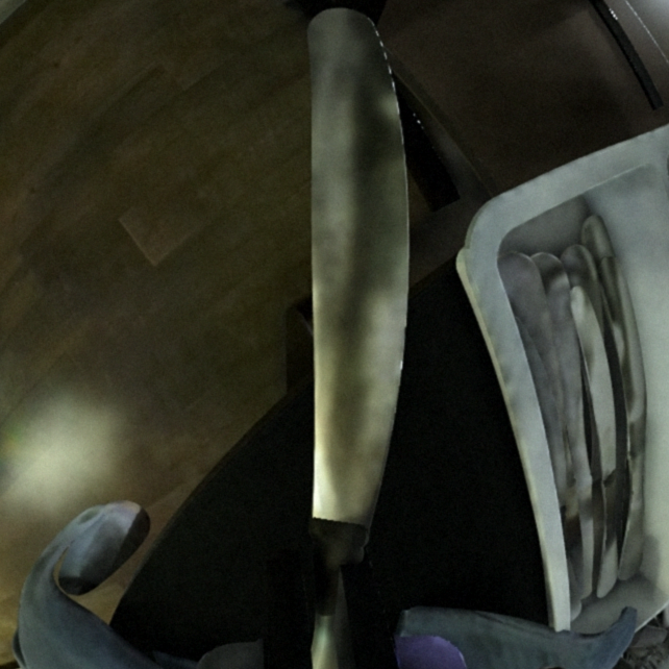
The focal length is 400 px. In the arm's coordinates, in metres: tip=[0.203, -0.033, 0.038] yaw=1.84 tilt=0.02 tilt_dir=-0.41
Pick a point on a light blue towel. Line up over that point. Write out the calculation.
Light blue towel: pixel (53, 642)
Going straight down, the gripper lands at: (304, 451)
Offset right in the picture ≈ -0.144 m
Offset up in the picture ≈ -0.135 m
Picture right, in the arm's axes = (cos(yaw), sin(yaw)) = (cos(1.84), sin(1.84)) = (-0.266, 0.964)
Picture up, in the arm's axes = (-sin(yaw), cos(yaw)) = (-0.964, -0.266)
Move = offset right · picture right + offset up · picture up = -0.144 · (-0.266, 0.964) + (-0.135) · (-0.964, -0.266) = (0.168, -0.103) m
Goal = tip + move = (0.203, -0.033) + (0.168, -0.103) = (0.371, -0.136) m
Distance to move = √(0.168² + (-0.103)²) = 0.197 m
Lined up before moving (within 0.02 m)? 0.197 ≥ 0.02, so no
